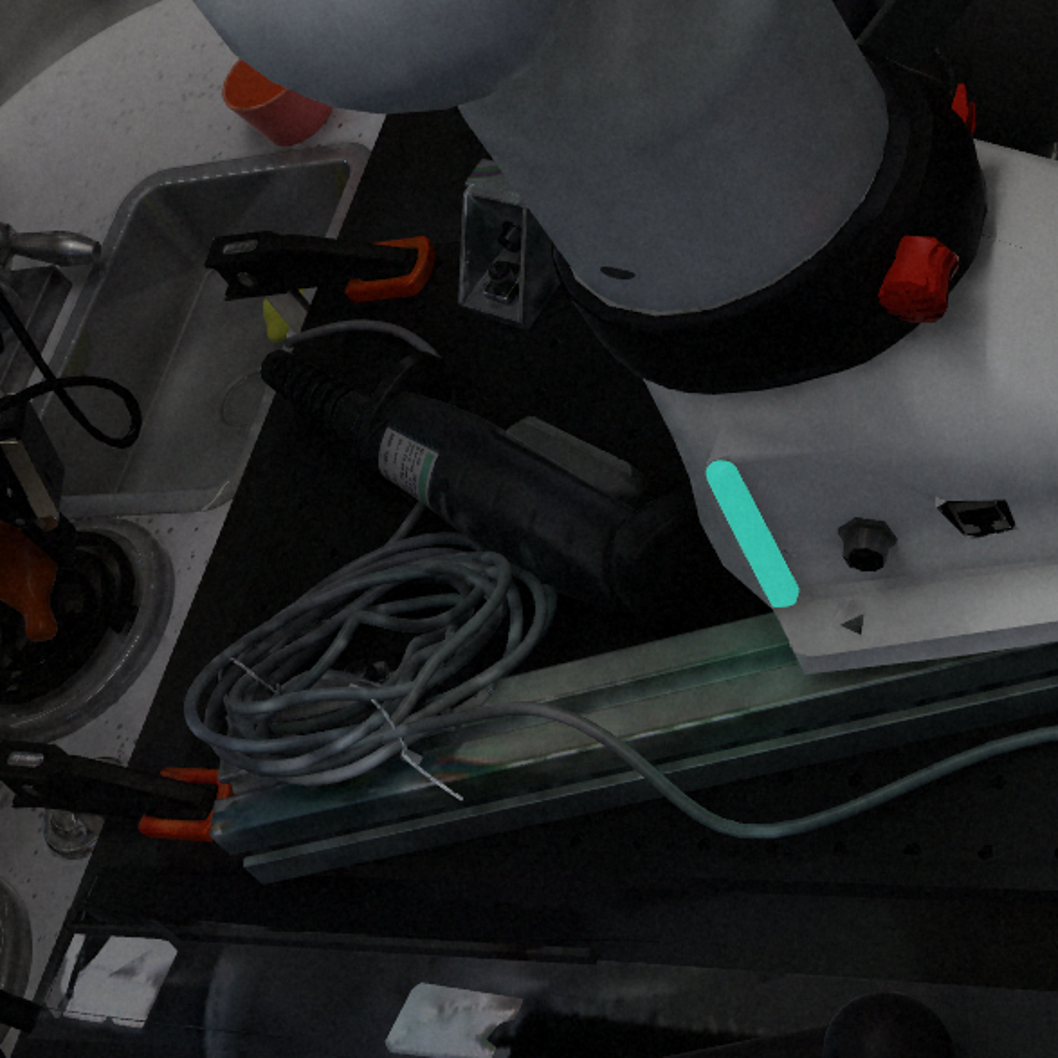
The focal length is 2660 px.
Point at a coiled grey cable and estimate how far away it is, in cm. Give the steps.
Pixel: (339, 608)
Endpoints: (214, 749), (526, 571)
Apparent span = √((526 - 214)² + (749 - 571)²) = 359 px
Actual span ≈ 13.8 cm
Distance from the camera = focal length × actual span / apparent span = 2660 × 13.8 / 359 = 102.3 cm
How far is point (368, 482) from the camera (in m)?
1.10
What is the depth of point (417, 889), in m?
0.97
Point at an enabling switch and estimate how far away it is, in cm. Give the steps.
Pixel: (428, 449)
Endpoints: (461, 533), (527, 416)
Apparent span = √((527 - 461)² + (533 - 416)²) = 134 px
Actual span ≈ 5.2 cm
Distance from the camera = focal length × actual span / apparent span = 2660 × 5.2 / 134 = 103.2 cm
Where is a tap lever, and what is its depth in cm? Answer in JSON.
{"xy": [0, 240], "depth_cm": 155.8}
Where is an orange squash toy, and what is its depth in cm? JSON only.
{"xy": [27, 590], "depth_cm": 132.9}
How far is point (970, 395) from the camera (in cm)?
79.4
